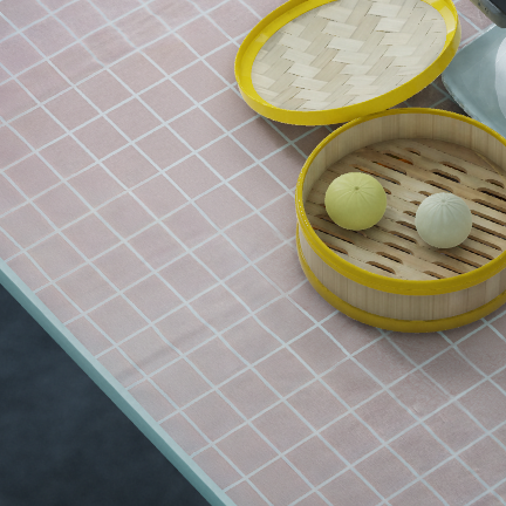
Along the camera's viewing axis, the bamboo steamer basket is 2.9 meters out.
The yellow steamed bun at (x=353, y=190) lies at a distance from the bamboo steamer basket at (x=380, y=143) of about 0.1 meters.
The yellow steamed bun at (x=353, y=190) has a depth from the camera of 2.8 meters.
